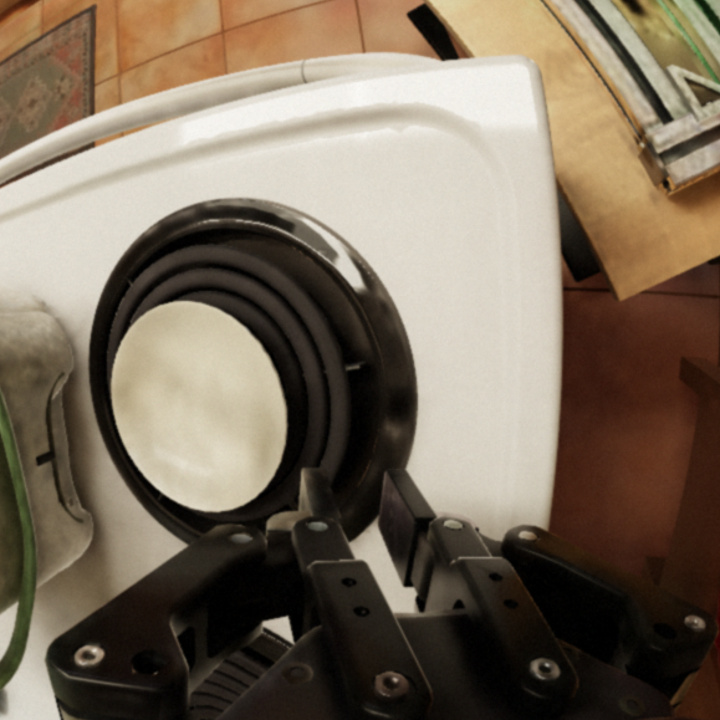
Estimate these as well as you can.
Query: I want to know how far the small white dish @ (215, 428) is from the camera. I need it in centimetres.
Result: Around 25 cm.
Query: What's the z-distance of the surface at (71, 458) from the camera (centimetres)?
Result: Around 31 cm.
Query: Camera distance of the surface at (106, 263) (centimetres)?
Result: Around 28 cm.
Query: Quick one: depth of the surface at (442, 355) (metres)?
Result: Around 0.22 m.
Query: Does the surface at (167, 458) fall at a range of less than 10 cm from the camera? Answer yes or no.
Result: No.
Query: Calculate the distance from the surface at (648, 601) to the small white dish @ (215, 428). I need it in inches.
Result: Around 8 in.
